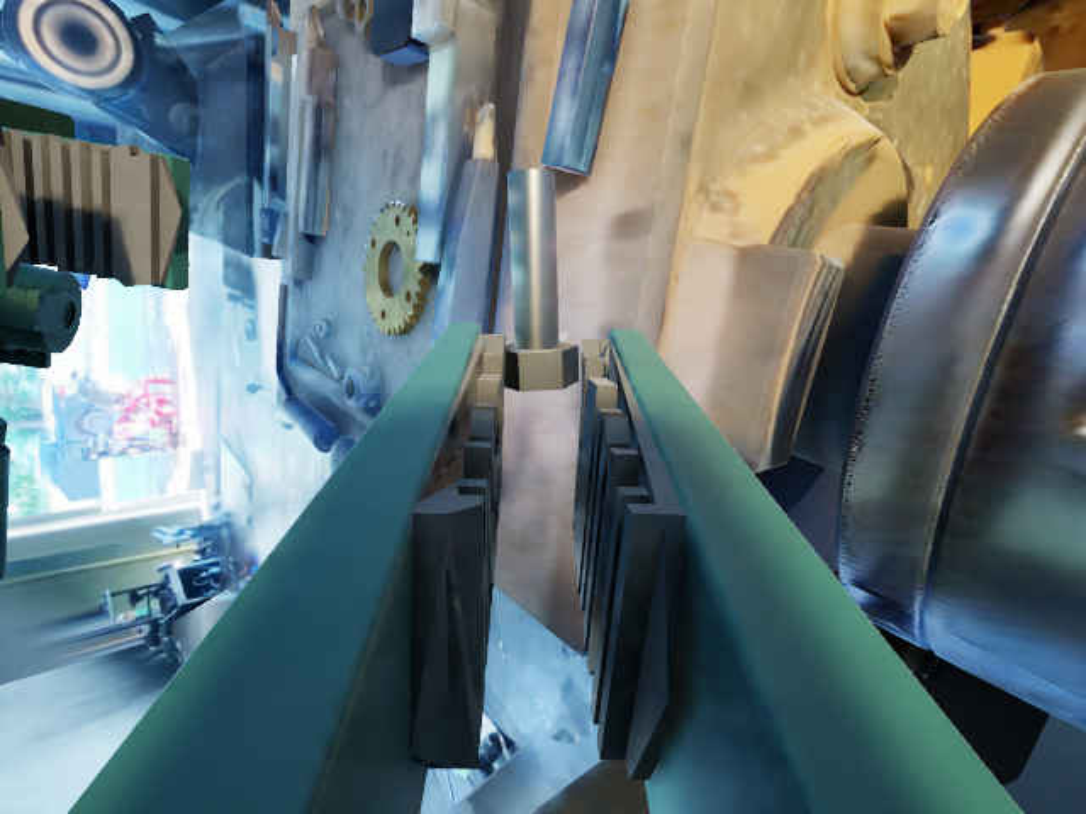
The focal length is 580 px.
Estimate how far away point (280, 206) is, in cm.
48.3
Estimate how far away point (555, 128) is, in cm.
21.7
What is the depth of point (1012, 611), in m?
0.168
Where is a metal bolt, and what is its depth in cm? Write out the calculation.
Pixel: (535, 245)
Edges: (541, 169), (541, 389)
Size in pixels = 389 − 169 = 220 px
True size ≈ 2.7 cm
Distance = focal length × true size / size in pixels = 580 × 2.7 / 220 = 7.1 cm
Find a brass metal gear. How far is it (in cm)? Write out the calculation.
Pixel: (389, 321)
Edges: (398, 200), (398, 335)
Size in pixels = 335 − 200 = 135 px
True size ≈ 7.8 cm
Distance = focal length × true size / size in pixels = 580 × 7.8 / 135 = 33.5 cm
